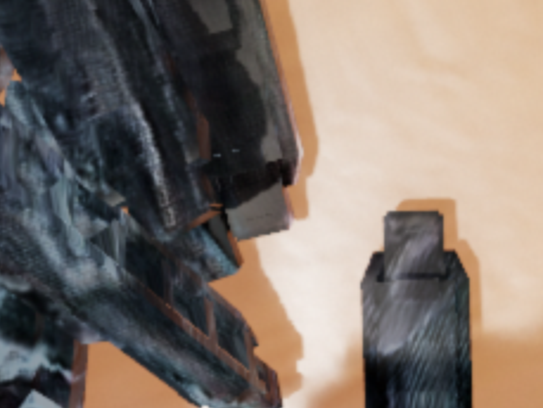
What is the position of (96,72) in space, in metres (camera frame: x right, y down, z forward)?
(-0.020, -0.016, 0.122)

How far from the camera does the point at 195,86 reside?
5.29 inches

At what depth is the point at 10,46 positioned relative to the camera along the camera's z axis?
0.119m

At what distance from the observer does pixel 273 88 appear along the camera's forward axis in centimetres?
13.5

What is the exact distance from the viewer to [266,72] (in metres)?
0.135

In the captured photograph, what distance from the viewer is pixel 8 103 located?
0.142 metres

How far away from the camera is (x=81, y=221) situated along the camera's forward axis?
0.125m

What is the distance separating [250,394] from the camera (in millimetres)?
130

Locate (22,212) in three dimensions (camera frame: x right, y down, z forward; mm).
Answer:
(-26, 1, 109)

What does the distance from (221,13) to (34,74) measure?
0.025 m

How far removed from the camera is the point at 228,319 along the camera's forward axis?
0.447 feet

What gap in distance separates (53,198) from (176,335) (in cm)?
2.2

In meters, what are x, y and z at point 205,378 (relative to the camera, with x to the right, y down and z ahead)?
(-0.008, 0.022, 0.126)

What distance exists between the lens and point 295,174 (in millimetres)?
137
